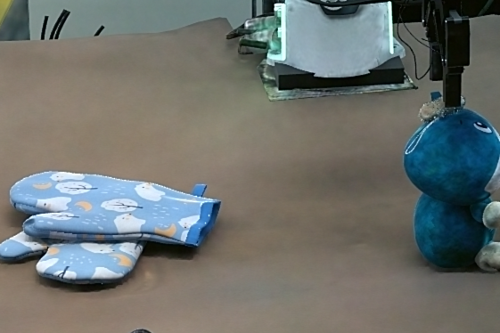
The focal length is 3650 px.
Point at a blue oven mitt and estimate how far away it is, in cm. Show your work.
Location: (76, 210)
Edge pixels: (10, 201), (216, 218)
Apparent size = sqrt((216 - 10)^2 + (218 - 201)^2) = 207 px
Actual size ≈ 25.6 cm
Depth = focal length * actual size / apparent size = 3650 * 25.6 / 207 = 451.4 cm
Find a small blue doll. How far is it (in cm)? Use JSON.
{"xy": [465, 152], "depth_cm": 431.1}
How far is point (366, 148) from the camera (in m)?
4.726
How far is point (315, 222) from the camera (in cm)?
452.2
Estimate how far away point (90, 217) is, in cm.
446.2
